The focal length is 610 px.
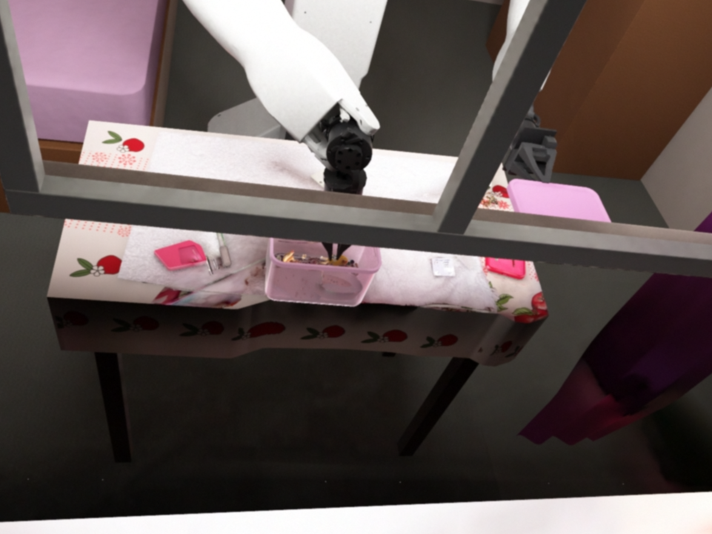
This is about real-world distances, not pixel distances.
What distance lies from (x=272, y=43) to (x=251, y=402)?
111.4 cm

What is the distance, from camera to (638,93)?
239.9 centimetres

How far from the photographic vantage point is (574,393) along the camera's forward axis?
53.25 inches

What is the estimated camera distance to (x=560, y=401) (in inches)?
54.60

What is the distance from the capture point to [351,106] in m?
0.786

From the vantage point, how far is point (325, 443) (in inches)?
64.28

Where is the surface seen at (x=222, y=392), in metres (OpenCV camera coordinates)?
(-0.366, 0.343, 1.661)

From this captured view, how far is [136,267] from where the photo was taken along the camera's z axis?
97.2 cm

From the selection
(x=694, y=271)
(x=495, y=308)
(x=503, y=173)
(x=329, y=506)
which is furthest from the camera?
(x=329, y=506)

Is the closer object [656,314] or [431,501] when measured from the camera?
[656,314]

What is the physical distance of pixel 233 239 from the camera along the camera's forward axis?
3.455 ft

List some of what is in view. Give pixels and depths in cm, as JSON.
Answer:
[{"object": "pink plastic case", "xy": [192, 250], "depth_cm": 101.0}]

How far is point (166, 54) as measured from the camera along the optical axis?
2286 mm

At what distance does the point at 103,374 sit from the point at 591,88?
203.4 centimetres

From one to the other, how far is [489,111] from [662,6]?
1914 mm

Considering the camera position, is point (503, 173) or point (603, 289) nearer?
point (503, 173)

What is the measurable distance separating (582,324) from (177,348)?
1.545 metres

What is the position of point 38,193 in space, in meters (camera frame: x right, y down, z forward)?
(-0.331, -0.076, 0.633)
